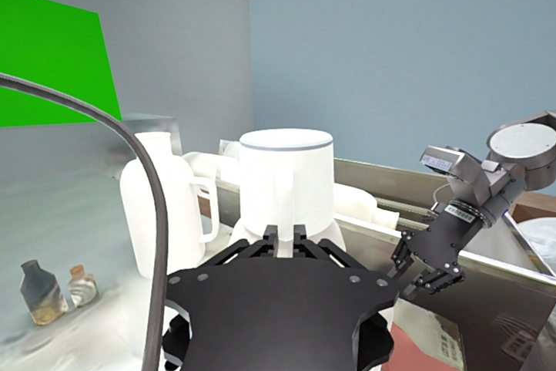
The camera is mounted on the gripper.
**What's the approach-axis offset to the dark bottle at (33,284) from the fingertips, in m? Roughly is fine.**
0.14

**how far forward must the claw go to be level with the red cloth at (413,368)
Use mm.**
93

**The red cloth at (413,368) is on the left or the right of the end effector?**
right

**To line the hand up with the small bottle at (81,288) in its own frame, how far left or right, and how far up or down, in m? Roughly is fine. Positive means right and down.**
[-0.35, 0.18]

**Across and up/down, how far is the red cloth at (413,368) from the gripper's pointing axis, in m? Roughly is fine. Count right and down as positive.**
[0.16, 0.23]

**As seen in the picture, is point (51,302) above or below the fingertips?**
below

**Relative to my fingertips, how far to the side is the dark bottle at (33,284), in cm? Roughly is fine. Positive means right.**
-38

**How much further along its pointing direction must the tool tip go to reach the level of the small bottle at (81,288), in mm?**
175

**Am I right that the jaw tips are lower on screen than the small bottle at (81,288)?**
no

